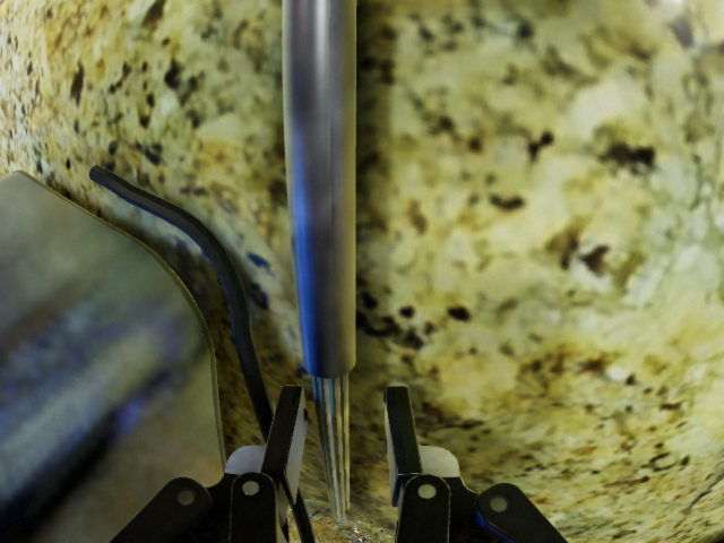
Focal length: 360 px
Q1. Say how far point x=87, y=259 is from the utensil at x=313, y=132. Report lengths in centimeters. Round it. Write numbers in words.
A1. nine centimetres

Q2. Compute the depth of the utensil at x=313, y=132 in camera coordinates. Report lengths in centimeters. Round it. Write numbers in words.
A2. seven centimetres

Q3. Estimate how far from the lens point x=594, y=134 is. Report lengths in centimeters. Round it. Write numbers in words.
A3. seven centimetres

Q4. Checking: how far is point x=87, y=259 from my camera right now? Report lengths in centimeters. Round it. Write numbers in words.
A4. ten centimetres

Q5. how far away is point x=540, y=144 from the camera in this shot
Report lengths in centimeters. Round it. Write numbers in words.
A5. eight centimetres

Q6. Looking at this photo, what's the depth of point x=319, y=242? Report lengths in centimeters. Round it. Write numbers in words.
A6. nine centimetres

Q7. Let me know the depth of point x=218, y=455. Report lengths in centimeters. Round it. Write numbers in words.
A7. seventeen centimetres

